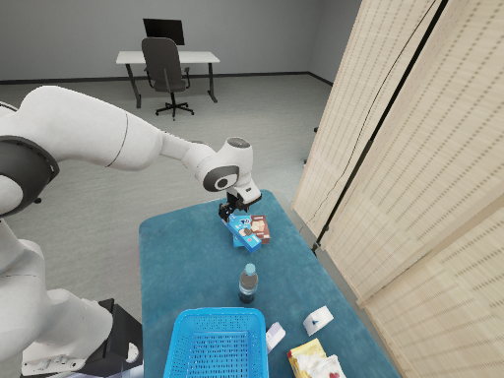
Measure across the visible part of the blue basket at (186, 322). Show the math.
Real size: about 27.1 cm
Opposite edges: (170, 342), (266, 342)
Apparent size = 266 - 170 = 96 px
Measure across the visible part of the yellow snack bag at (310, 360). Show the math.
Real size: about 8.8 cm
Opposite edges: (297, 368), (325, 353)
Apparent size = sqrt((325 - 297)^2 + (368 - 353)^2) = 32 px
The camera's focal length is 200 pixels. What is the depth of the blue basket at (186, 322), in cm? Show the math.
Distance = focal length * real size / apparent size = 200 * 27.1 / 96 = 56.5 cm
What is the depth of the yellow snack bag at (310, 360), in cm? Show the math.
Distance = focal length * real size / apparent size = 200 * 8.8 / 32 = 55.0 cm
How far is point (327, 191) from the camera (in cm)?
151.5
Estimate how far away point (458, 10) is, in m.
0.687
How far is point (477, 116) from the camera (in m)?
0.693
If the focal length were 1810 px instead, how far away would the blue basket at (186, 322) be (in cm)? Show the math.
Distance = focal length * real size / apparent size = 1810 * 27.1 / 96 = 510.9 cm
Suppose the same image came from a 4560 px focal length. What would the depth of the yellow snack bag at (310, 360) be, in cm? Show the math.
Distance = focal length * real size / apparent size = 4560 * 8.8 / 32 = 1254.0 cm
